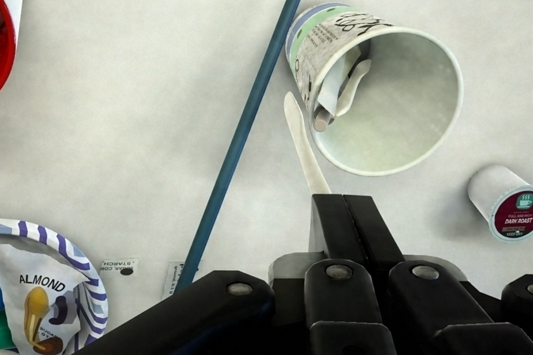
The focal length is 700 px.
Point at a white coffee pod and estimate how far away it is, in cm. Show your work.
Location: (510, 207)
Opposite edges: (500, 165), (500, 240)
Size in pixels = 240 - 165 = 75 px
Physical size ≈ 6.0 cm
Depth = focal length × physical size / size in pixels = 700 × 6.0 / 75 = 56.0 cm
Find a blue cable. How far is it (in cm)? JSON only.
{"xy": [288, 14], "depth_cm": 41.2}
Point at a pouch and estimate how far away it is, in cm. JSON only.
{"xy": [45, 279], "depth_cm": 47.6}
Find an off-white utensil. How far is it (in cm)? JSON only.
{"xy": [313, 177], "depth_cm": 20.2}
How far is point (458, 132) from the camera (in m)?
0.535
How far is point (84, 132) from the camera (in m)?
0.483
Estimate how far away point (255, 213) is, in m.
0.534
